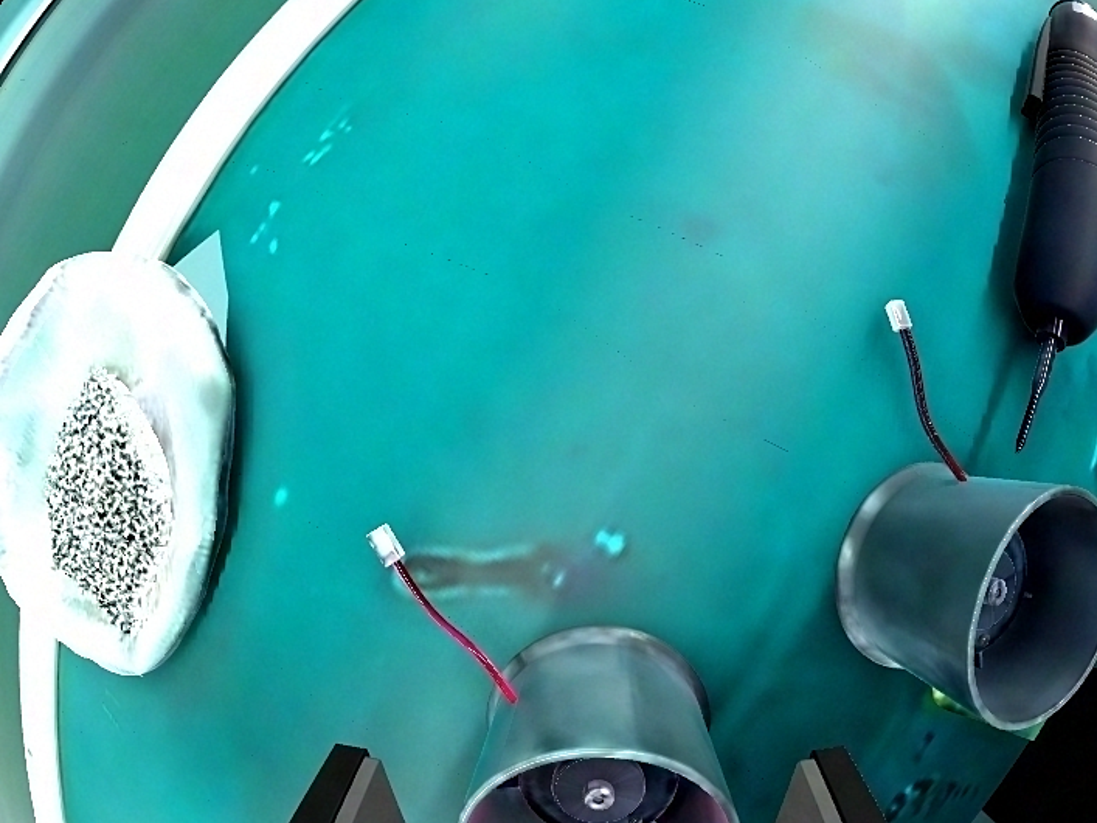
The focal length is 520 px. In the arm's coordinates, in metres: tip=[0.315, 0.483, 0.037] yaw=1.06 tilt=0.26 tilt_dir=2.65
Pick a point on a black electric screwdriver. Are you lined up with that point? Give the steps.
Black electric screwdriver: at (1065, 235)
Going straight down, the gripper lands at: (590, 772)
Offset right in the image: about 0.133 m
Offset up in the image: about 0.129 m
Image right, in the arm's axes = (cos(yaw), sin(yaw)) = (cos(1.06), sin(1.06)) = (0.489, 0.872)
Image up, in the arm's axes = (-sin(yaw), cos(yaw)) = (-0.872, 0.489)
Move = offset right * image right + offset up * image up = 0.133 * (0.489, 0.872) + 0.129 * (-0.872, 0.489) = (-0.047, 0.179) m
New position = tip + move = (0.315, 0.483) + (-0.047, 0.179) = (0.268, 0.662) m
Distance to move = sqrt((-0.047)^2 + 0.179^2) = 0.185 m
Lined up (within 0.02 m)? 0.185 >= 0.02, so no
